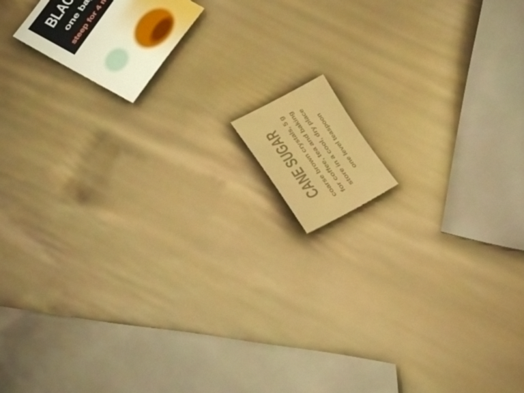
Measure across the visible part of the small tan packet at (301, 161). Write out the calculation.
Actual span ≈ 4.3 cm
Edge pixels: (272, 182), (355, 125)
Apparent span = √((355 - 272)² + (182 - 125)²) = 101 px
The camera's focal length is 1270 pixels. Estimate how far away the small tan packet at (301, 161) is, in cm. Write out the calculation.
Distance = focal length × actual span / apparent span = 1270 × 4.3 / 101 = 54.1 cm
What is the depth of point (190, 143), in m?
0.539
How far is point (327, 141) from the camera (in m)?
0.529
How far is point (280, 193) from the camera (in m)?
0.522
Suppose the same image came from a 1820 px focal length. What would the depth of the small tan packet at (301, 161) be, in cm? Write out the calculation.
Distance = focal length × actual span / apparent span = 1820 × 4.3 / 101 = 77.5 cm
